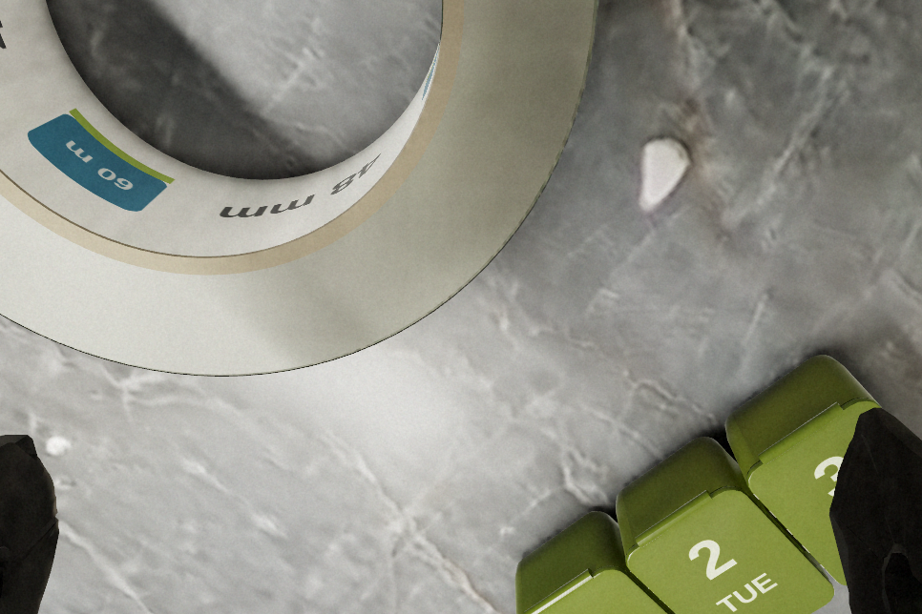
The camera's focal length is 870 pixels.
Q: Work out how far the gripper fingertips are from the point at (345, 66). (in mm)
A: 92 mm.
Q: The point at (601, 318) closer than 200 mm to the fingertips?
A: Yes.
Q: Is the point at (168, 93) positioned to the left or right of the gripper in this frame?
A: Left.
